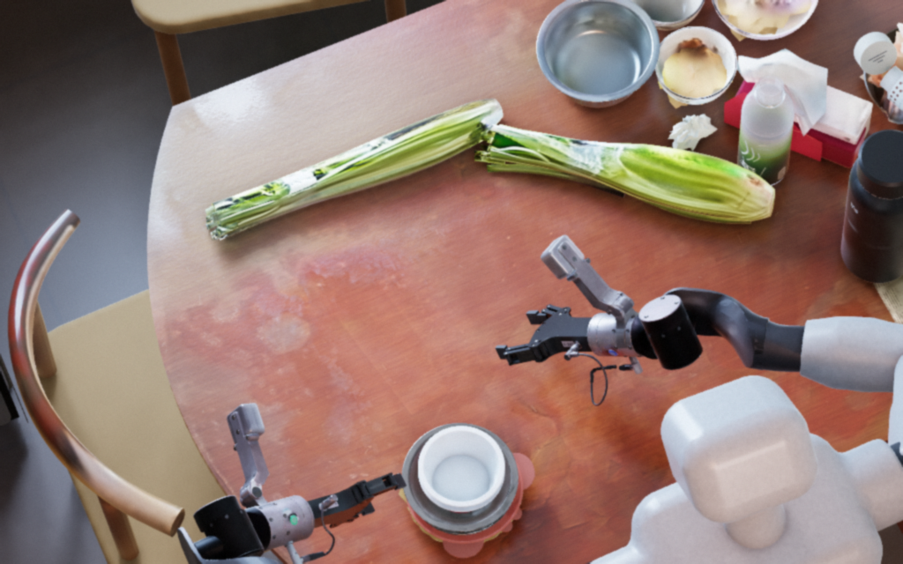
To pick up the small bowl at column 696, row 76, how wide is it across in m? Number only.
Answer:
0.1
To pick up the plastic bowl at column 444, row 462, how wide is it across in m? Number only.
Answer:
0.1
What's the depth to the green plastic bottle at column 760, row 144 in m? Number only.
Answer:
4.5
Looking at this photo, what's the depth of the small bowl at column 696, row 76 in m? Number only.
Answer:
4.7
